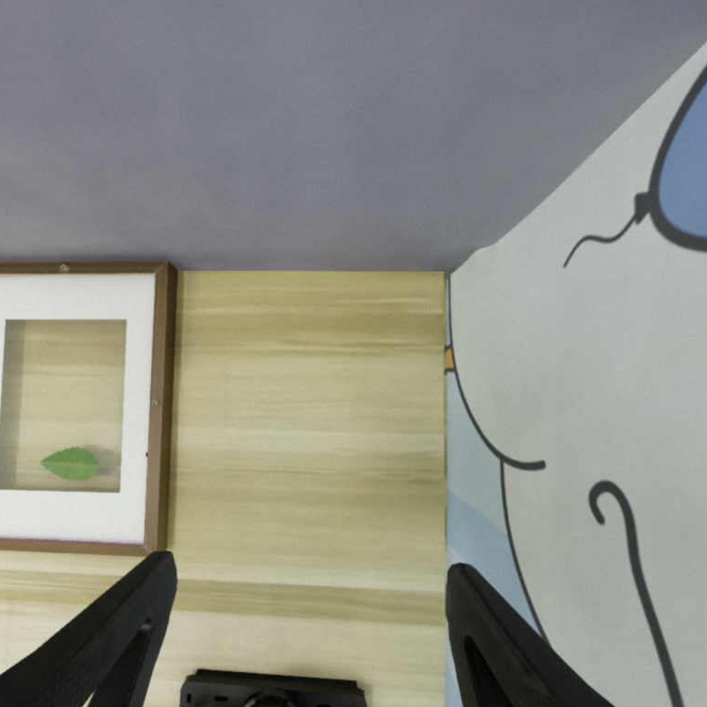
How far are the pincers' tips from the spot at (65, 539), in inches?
16.2 inches

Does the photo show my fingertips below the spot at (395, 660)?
no

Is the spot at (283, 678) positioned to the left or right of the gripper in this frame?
left

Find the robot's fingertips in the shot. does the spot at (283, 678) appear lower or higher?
lower

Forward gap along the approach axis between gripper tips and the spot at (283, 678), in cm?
14.0 centimeters

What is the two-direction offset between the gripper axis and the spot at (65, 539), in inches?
10.9 inches to the left; 9.1 inches down

